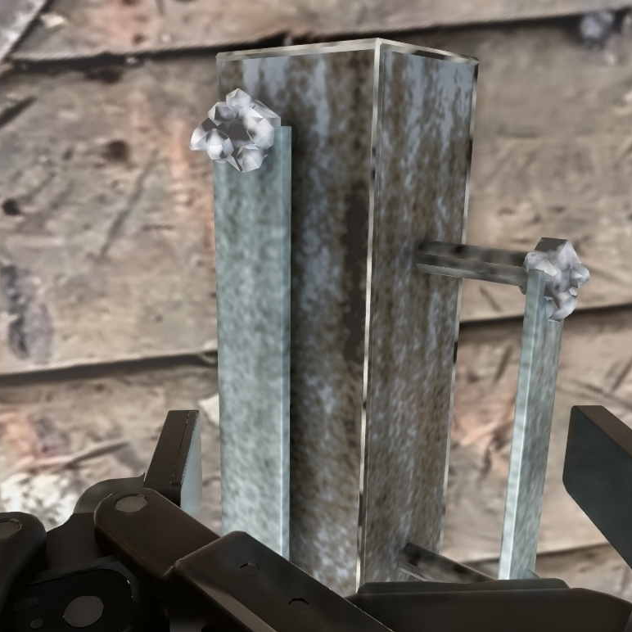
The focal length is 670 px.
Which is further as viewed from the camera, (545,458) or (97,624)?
(545,458)

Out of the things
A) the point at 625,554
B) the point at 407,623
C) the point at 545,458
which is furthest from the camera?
the point at 545,458

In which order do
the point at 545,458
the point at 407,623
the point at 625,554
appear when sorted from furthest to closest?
the point at 545,458, the point at 625,554, the point at 407,623

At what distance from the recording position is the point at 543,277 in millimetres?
139

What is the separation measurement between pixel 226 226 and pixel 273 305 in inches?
0.84

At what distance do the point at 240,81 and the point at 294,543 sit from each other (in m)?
0.118

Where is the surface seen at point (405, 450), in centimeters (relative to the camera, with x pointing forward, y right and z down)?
(17.5, 2.3, 3.5)

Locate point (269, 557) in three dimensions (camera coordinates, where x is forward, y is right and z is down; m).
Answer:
(0.088, -0.006, 0.032)

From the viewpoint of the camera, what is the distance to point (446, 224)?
0.559ft

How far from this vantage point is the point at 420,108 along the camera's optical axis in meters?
0.151

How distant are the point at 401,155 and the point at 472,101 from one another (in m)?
0.035

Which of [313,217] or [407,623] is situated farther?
[313,217]

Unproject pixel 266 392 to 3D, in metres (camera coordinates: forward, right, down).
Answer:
(0.154, -0.011, 0.018)

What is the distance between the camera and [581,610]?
89 millimetres

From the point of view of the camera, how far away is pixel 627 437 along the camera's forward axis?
14.0cm

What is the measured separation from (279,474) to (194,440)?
2.8 cm

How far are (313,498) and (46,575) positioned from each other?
3.24 inches

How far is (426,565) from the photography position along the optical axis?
0.179 m

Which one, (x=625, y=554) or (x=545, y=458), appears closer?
(x=625, y=554)

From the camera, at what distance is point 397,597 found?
0.091 metres

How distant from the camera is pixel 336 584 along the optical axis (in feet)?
0.562

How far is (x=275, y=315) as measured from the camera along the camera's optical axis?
0.147m

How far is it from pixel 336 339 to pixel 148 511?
0.064 meters
